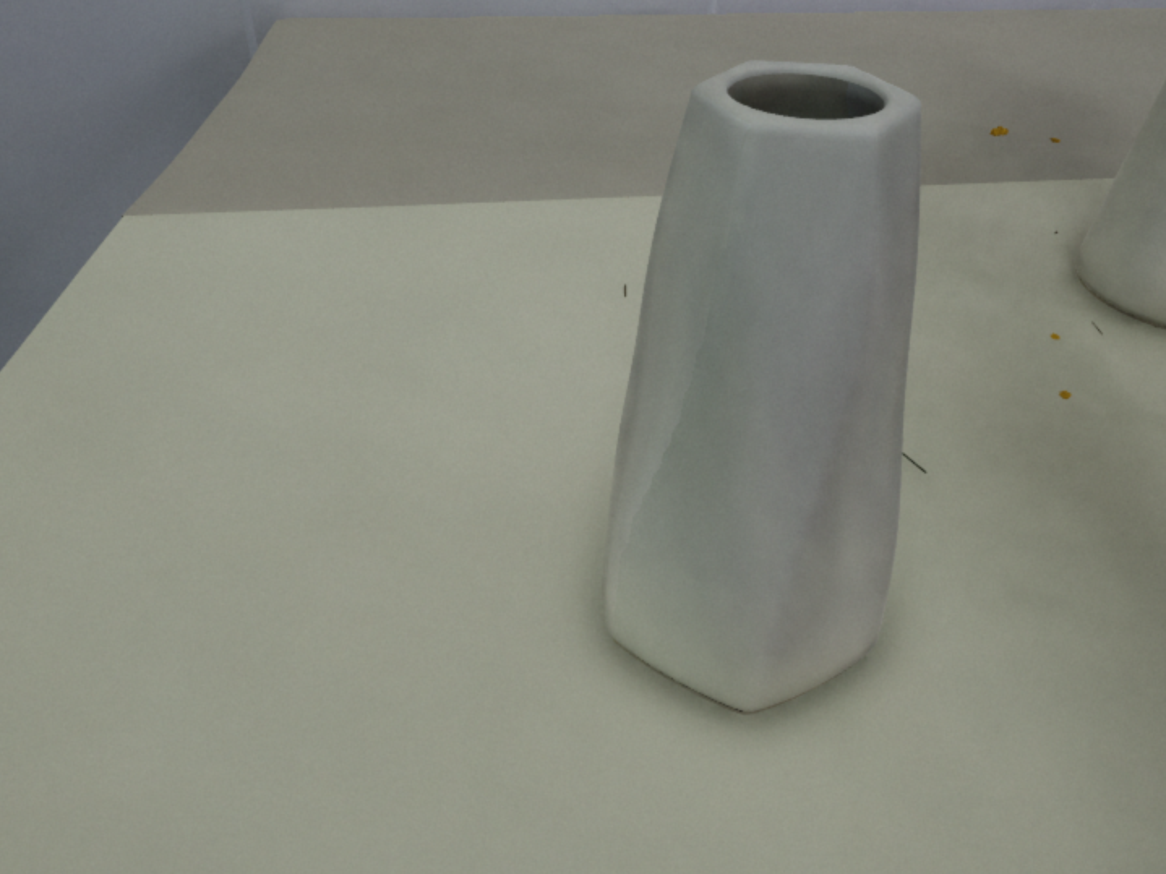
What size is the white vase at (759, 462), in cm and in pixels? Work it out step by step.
Physical size ≈ 15.0 cm
Edges: (732, 711), (804, 63)
Apparent size = √((804 - 732)² + (711 - 63)²) = 652 px
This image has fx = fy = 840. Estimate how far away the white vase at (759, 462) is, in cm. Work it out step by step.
Distance from the camera = focal length × physical size / apparent size = 840 × 15.0 / 652 = 19.3 cm
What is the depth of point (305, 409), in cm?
30.2
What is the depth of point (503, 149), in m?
0.505
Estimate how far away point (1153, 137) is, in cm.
34.4
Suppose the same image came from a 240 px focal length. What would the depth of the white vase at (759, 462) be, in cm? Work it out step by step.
Distance from the camera = focal length × physical size / apparent size = 240 × 15.0 / 652 = 5.5 cm
